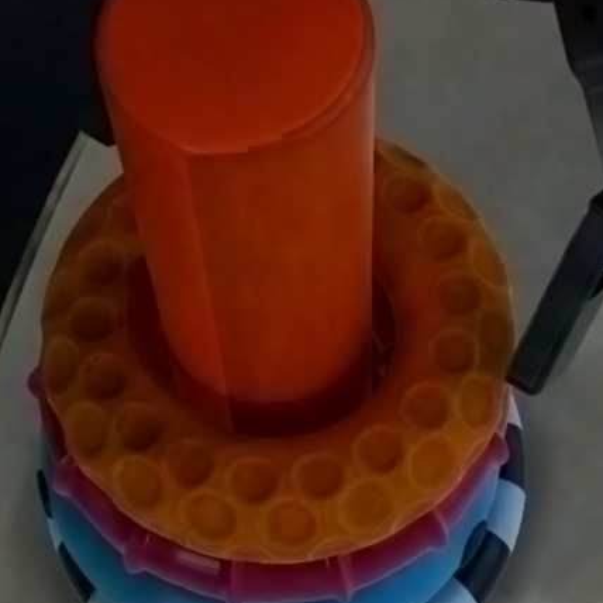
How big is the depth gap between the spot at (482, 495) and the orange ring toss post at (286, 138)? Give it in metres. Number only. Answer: 0.133
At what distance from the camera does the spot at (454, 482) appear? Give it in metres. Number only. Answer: 0.367
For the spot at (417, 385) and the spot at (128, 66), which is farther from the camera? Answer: spot at (417, 385)
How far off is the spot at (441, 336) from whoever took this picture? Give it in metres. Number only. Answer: 0.370
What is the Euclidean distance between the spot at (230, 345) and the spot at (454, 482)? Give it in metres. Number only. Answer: 0.052
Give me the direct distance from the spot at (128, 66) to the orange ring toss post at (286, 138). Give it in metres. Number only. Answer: 0.025
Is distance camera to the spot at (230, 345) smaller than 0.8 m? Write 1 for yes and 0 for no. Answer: 1
